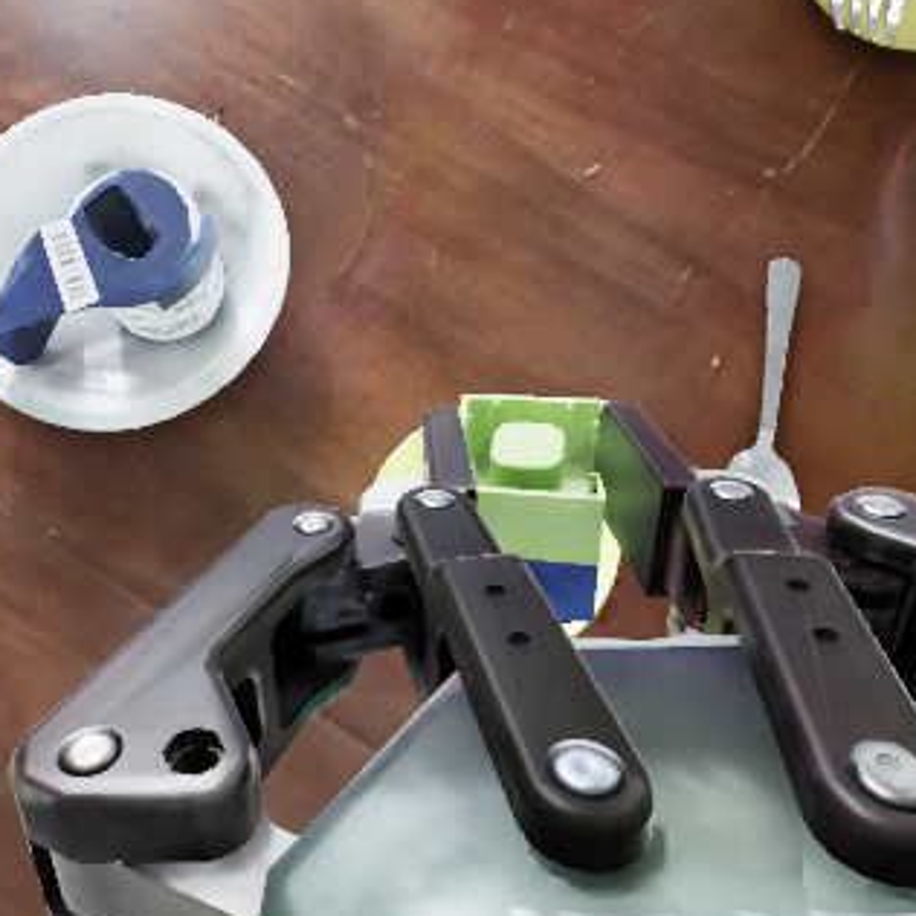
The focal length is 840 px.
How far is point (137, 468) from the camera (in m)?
0.344
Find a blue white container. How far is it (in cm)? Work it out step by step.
Pixel: (128, 213)
Edge pixels: (8, 276), (217, 245)
Size in the image = √((217 − 8)² + (276 − 245)²) = 211 px
Physical size ≈ 7.5 cm
Depth = focal length × physical size / size in the image = 840 × 7.5 / 211 = 29.9 cm
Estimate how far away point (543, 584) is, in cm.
18.2
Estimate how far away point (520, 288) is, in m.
0.355
